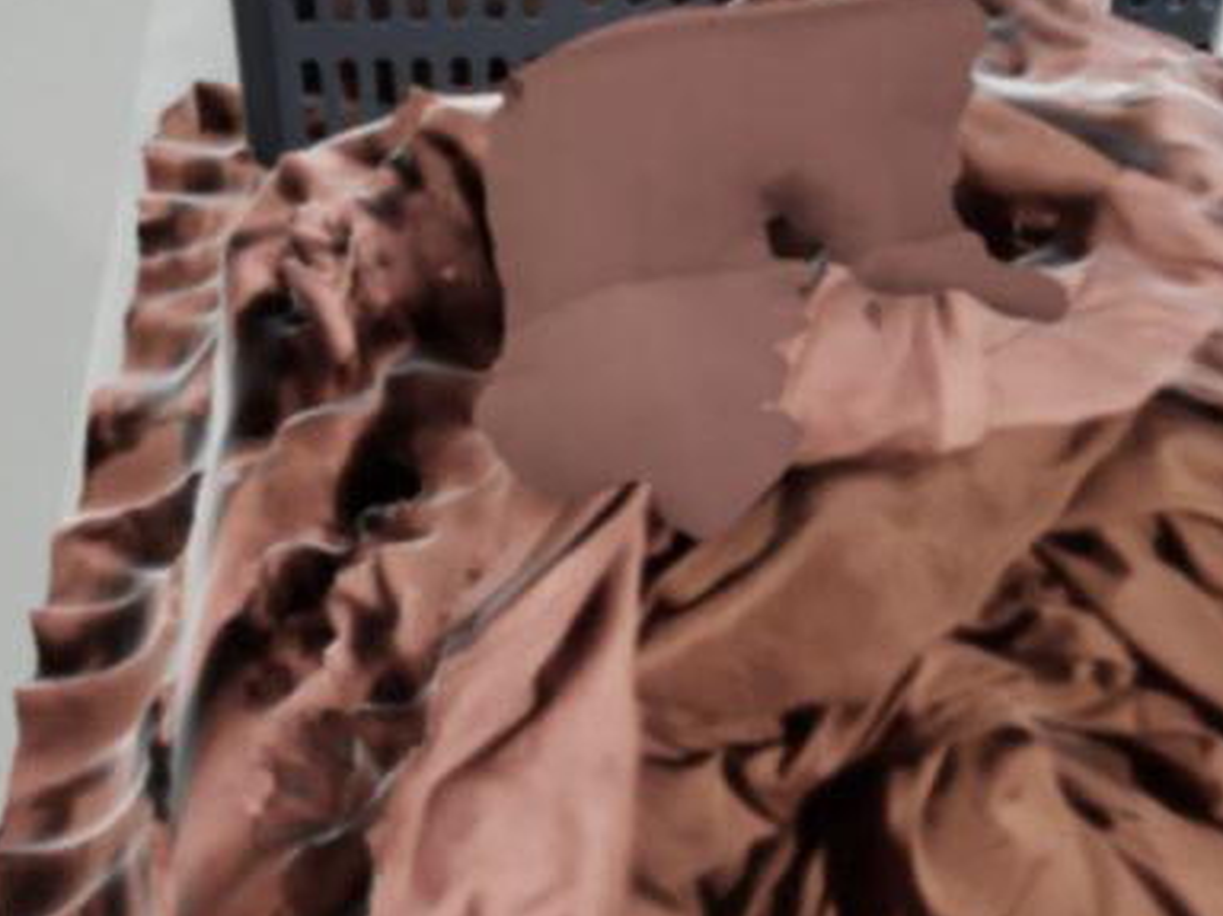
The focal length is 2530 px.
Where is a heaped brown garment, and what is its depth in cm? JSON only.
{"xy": [1211, 346], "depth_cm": 71.0}
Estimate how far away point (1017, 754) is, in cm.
61.3
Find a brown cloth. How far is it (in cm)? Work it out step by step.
Location: (624, 288)
Endpoints: (670, 10), (798, 453)
Span in pixels = sqrt((798 - 670)**2 + (453 - 10)**2) = 461 px
Actual span ~ 12.3 cm
Distance = focal length * actual span / span in pixels = 2530 * 12.3 / 461 = 67.5 cm
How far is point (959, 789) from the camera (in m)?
0.611
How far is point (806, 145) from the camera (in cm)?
67.7
